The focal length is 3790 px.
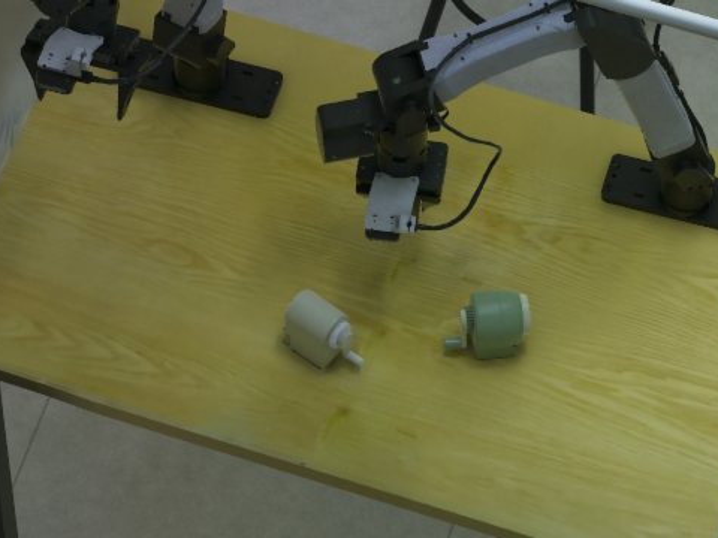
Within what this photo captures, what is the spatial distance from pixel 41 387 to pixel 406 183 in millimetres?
497

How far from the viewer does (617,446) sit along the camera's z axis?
4427mm

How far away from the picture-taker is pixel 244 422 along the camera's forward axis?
14.564 feet

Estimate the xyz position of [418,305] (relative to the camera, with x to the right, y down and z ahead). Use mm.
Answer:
(71, 44, 4535)

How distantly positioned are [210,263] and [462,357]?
33.1 cm

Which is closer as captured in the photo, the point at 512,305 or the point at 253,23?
the point at 512,305

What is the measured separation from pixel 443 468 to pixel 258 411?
0.755ft

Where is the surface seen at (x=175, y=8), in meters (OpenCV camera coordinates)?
(-0.221, -0.315, 4.561)

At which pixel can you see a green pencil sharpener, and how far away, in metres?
(500, 331), 4.444 metres

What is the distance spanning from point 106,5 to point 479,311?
580 mm

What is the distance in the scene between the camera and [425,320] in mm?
4523

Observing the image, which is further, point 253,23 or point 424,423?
point 253,23

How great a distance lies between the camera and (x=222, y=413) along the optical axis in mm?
4446

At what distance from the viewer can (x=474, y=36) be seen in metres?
4.27

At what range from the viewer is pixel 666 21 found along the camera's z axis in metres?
3.45

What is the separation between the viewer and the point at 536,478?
4400 millimetres

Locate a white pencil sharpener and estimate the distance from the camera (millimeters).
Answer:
(304, 319), 4436 millimeters

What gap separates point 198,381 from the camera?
175.98 inches
